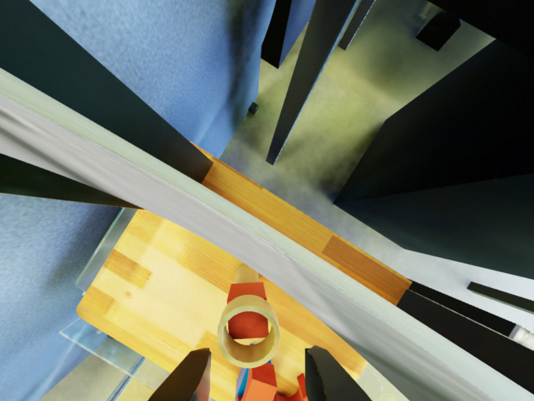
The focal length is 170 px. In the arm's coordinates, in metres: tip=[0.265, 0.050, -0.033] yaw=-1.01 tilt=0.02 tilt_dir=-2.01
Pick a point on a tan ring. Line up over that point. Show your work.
Tan ring: at (266, 347)
Where the gripper would land: (255, 328)
Error right in the image: about 0.007 m
Error up in the image: about -0.008 m
Image right, in the arm's axes = (cos(yaw), sin(yaw)) = (cos(-1.01), sin(-1.01)) = (0.532, -0.847)
Image up, in the arm's axes = (-sin(yaw), cos(yaw)) = (0.847, 0.532)
Move = error right * image right + error up * image up = 0.007 * (0.532, -0.847) + (-0.008) * (0.847, 0.532) = (-0.003, -0.010) m
Target = tip + move = (0.265, 0.050) + (-0.003, -0.010) = (0.262, 0.040) m
Distance to move = sqrt((-0.003)^2 + (-0.010)^2) = 0.010 m
Lined up before the move (within 0.02 m)? 0.010 < 0.02, so yes
